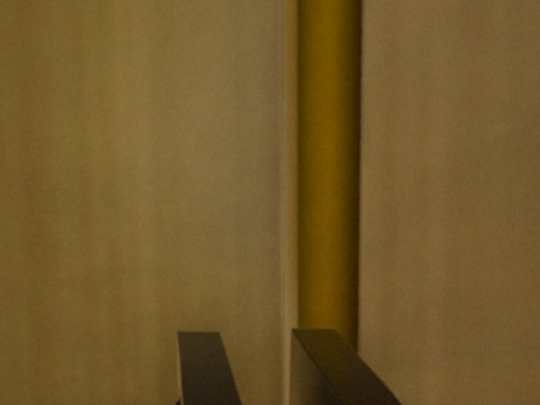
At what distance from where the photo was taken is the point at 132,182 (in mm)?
157

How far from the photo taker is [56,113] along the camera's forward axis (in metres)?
0.16

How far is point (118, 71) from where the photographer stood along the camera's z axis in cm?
15.6

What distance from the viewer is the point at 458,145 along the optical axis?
140 millimetres

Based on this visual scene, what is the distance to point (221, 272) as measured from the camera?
154mm

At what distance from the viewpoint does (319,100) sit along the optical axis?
16.5cm

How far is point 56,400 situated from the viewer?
16.8 centimetres

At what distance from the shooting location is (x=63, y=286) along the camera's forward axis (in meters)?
0.16

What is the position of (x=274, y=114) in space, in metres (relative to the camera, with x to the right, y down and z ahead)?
(0.000, -0.019, 0.148)

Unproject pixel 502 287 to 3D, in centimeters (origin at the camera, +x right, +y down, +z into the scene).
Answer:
(4.5, 1.7, 14.1)

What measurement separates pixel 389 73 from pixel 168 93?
0.05 m

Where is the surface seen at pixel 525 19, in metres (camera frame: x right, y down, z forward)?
(0.046, -0.034, 0.136)

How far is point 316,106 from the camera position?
0.17 meters
